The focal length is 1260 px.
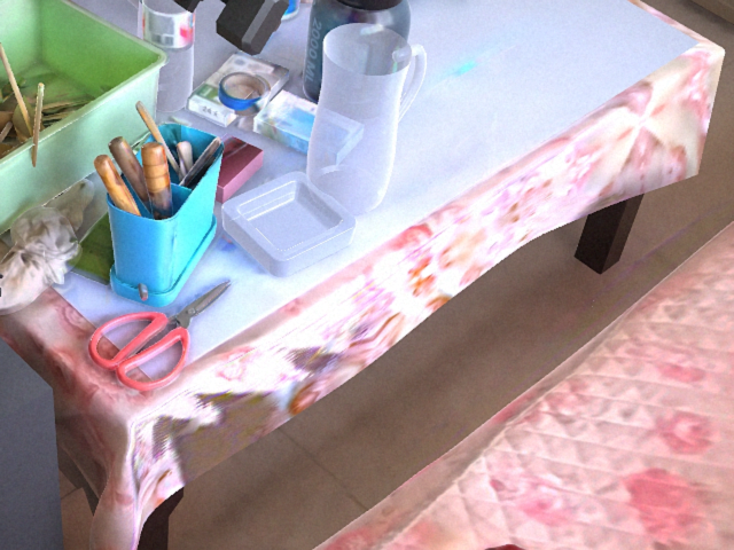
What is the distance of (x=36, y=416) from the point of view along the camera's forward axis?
1225 mm

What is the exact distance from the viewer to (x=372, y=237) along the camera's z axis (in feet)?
4.97

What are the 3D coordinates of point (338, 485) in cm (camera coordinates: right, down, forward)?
(-4.0, 30.3, 181.7)

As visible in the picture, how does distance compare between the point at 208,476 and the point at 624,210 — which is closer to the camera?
the point at 208,476

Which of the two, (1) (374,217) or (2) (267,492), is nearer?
(1) (374,217)

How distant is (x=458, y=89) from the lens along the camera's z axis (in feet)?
5.75

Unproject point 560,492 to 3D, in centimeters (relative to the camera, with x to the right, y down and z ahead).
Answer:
(20.3, 22.8, 132.4)

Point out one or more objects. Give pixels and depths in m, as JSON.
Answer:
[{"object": "blue tape roll", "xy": [236, 79], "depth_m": 1.649}, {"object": "flat box", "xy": [207, 93], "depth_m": 1.639}, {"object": "crumpled cloth rag", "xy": [47, 254], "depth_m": 1.375}, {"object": "translucent water jug", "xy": [367, 122], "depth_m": 1.431}, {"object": "red scissors", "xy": [123, 362], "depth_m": 1.312}, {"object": "square shallow dish", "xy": [280, 215], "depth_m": 1.505}]

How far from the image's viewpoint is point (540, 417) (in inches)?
54.89

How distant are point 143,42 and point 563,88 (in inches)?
23.77

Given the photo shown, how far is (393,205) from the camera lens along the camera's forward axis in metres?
1.56

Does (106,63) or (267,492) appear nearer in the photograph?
(106,63)

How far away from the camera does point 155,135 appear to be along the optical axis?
1.39 meters

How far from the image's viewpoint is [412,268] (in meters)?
1.53

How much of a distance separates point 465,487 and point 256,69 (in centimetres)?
67.7

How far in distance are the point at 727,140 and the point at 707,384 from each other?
119.1cm

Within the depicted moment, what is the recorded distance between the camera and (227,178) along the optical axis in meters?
1.52

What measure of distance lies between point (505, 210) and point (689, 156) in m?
0.52
